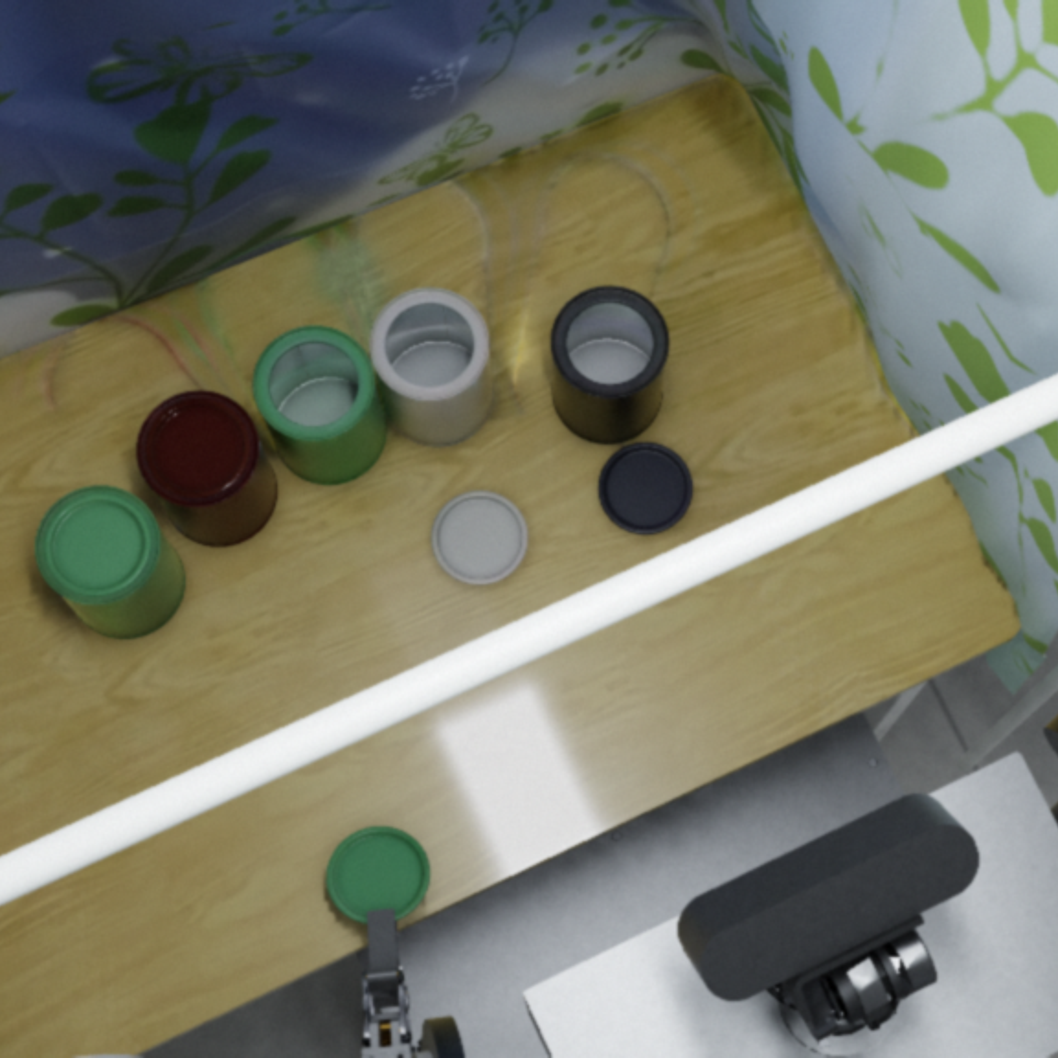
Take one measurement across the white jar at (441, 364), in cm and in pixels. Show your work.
Actual size: about 9.8 cm
Edges: (376, 376), (489, 357)
Size in the image = sqrt((489 - 376)^2 + (376 - 357)^2) = 115 px
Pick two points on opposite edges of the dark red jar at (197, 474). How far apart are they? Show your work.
Actual size: about 9.9 cm
Edges: (159, 499), (258, 436)
Size in the image = sqrt((258 - 159)^2 + (499 - 436)^2) = 117 px
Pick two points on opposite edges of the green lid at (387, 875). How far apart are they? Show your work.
Actual size: about 8.7 cm
Edges: (326, 875), (429, 875)
Size in the image = 429 - 326 = 103 px
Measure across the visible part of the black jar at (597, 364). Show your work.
Actual size: about 9.6 cm
Edges: (553, 364), (664, 364)
Size in the image = 664 - 553 = 111 px
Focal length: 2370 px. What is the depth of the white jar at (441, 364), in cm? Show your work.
Distance = focal length * actual size / size in the image = 2370 * 9.8 / 115 = 202.0 cm
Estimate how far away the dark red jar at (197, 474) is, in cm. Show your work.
Distance = focal length * actual size / size in the image = 2370 * 9.9 / 117 = 200.5 cm
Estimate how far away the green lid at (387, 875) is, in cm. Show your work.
Distance = focal length * actual size / size in the image = 2370 * 8.7 / 103 = 200.2 cm
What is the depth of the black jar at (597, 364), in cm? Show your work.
Distance = focal length * actual size / size in the image = 2370 * 9.6 / 111 = 205.0 cm
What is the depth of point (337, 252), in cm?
219.7
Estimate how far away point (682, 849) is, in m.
2.38
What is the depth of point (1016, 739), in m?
2.87
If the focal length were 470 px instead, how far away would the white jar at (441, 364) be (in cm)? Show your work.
Distance = focal length * actual size / size in the image = 470 * 9.8 / 115 = 40.1 cm
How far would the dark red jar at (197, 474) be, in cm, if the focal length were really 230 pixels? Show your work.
Distance = focal length * actual size / size in the image = 230 * 9.9 / 117 = 19.5 cm
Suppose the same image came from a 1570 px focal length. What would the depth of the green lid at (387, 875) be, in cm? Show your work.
Distance = focal length * actual size / size in the image = 1570 * 8.7 / 103 = 132.6 cm
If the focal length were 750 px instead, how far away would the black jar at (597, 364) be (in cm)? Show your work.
Distance = focal length * actual size / size in the image = 750 * 9.6 / 111 = 64.9 cm
